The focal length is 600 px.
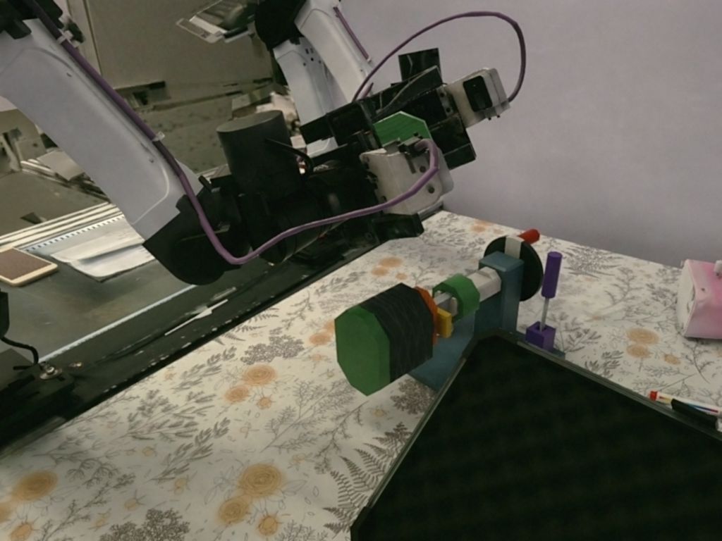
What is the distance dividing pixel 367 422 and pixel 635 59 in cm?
73.1

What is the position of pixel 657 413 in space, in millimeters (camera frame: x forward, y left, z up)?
(418, -207, -100)

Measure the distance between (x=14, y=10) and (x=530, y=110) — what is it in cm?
87.3

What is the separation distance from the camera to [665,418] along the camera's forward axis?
0.416 m

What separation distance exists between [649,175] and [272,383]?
725 millimetres

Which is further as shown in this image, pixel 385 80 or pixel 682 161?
pixel 682 161

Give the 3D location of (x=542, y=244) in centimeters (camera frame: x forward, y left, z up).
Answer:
(107.6, -32.7, 4.8)

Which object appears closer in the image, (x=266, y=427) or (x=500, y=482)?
(x=500, y=482)

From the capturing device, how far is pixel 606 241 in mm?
1102

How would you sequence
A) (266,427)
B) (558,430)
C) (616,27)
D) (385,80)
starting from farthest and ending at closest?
(616,27) > (385,80) > (266,427) > (558,430)

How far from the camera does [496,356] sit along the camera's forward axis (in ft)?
1.637

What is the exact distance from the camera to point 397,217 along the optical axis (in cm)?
59.4

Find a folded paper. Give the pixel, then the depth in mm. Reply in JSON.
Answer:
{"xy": [112, 256], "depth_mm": 1046}

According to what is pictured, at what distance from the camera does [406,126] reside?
0.681 metres

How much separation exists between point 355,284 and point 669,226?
552 millimetres

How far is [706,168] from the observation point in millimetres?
957

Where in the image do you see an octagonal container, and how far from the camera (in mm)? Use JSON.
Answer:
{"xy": [369, 353], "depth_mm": 595}

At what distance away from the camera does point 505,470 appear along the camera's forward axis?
44.4 cm

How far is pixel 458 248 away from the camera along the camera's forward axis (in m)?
1.067
